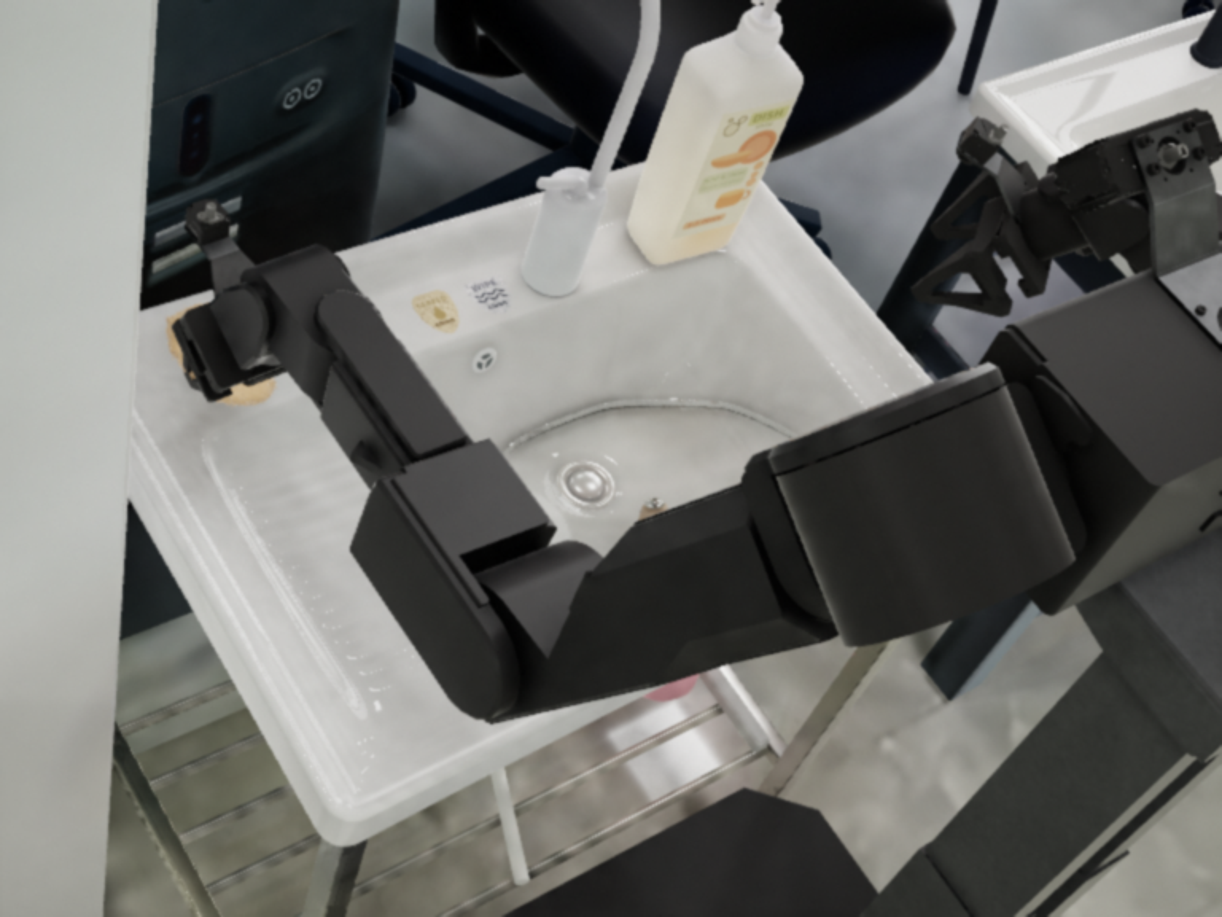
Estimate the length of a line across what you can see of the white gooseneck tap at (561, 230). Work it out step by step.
Physical size: about 5.4 cm
Edges: (534, 222), (592, 241)
Size in the image = sqrt((592 - 534)^2 + (241 - 222)^2) = 61 px
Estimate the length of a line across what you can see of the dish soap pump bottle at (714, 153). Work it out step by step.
Physical size: about 11.0 cm
Edges: (657, 129), (763, 174)
Size in the image = sqrt((763 - 657)^2 + (174 - 129)^2) = 115 px
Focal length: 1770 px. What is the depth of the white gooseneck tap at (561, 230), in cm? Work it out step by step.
Depth = focal length * physical size / size in the image = 1770 * 5.4 / 61 = 156.7 cm
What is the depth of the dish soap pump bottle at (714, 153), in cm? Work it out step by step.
Depth = focal length * physical size / size in the image = 1770 * 11.0 / 115 = 169.3 cm
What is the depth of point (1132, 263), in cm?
138.0
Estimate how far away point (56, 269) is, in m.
1.045
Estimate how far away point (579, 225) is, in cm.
154.9
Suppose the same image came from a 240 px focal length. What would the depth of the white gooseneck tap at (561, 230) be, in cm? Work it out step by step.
Depth = focal length * physical size / size in the image = 240 * 5.4 / 61 = 21.2 cm
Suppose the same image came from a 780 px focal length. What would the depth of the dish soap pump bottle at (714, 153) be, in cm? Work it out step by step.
Depth = focal length * physical size / size in the image = 780 * 11.0 / 115 = 74.6 cm
